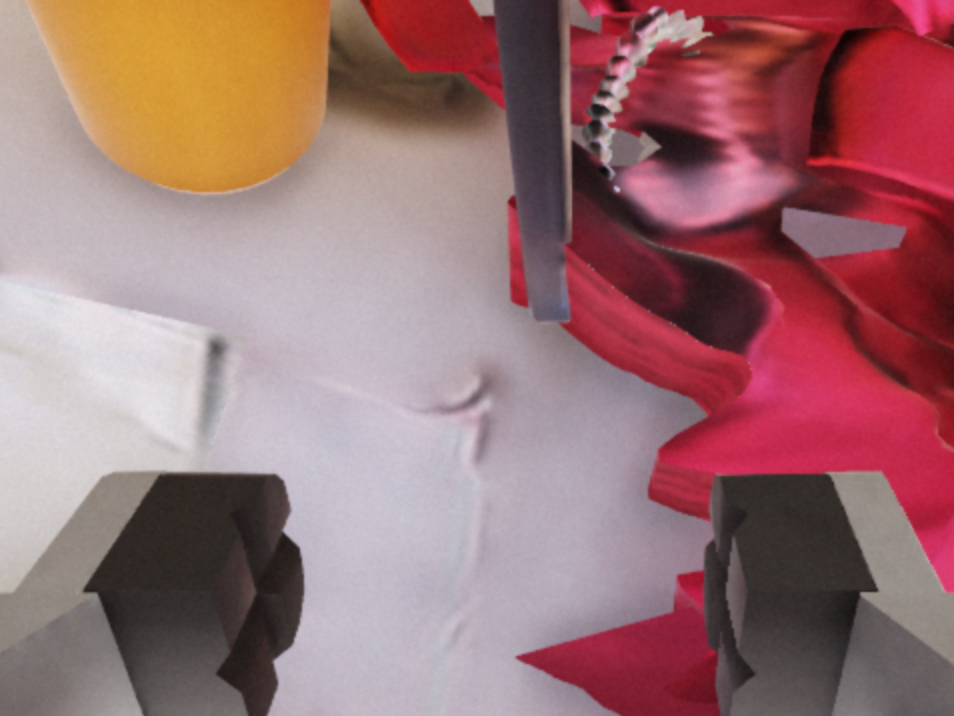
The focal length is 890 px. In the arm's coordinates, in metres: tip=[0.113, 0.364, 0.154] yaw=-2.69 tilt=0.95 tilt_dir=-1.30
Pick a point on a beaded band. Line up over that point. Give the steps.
Beaded band: at (653, 29)
Going straight down, the gripper lands at: (412, 640)
Offset right in the image ≈ 0.044 m
Offset up in the image ≈ 0.137 m
Image right, in the arm's axes = (cos(yaw), sin(yaw)) = (cos(-2.69), sin(-2.69)) = (-0.900, -0.436)
Image up, in the arm's axes = (-sin(yaw), cos(yaw)) = (0.436, -0.900)
Move = offset right × image right + offset up × image up = 0.044 × (-0.900, -0.436) + 0.137 × (0.436, -0.900) = (0.020, -0.142) m
New position = tip + move = (0.113, 0.364) + (0.020, -0.142) = (0.133, 0.222) m
Length of the move = √(0.020² + (-0.142)²) = 0.143 m
Lined up already (within 0.02 m)? 0.143 ≥ 0.02, so no
